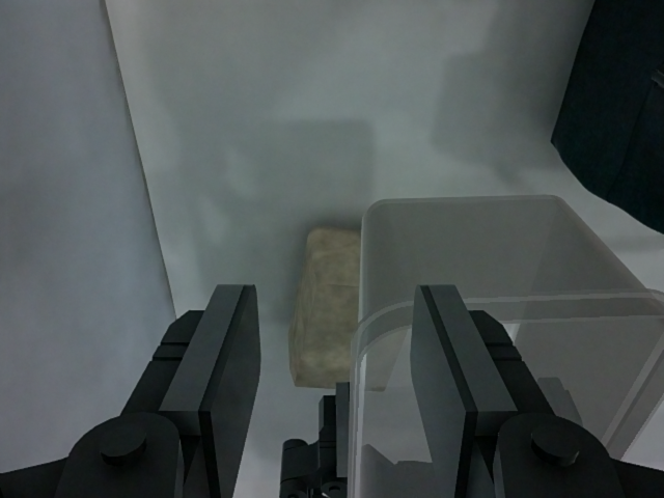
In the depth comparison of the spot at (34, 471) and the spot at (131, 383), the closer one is the spot at (34, 471).
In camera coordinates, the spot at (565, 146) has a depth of 0.260 metres.
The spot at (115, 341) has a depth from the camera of 0.248 metres.
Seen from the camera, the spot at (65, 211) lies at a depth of 0.197 metres.
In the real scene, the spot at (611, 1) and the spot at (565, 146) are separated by 0.066 metres, point to point.
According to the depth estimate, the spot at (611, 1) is 0.231 metres from the camera.
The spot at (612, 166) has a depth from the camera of 0.218 metres.
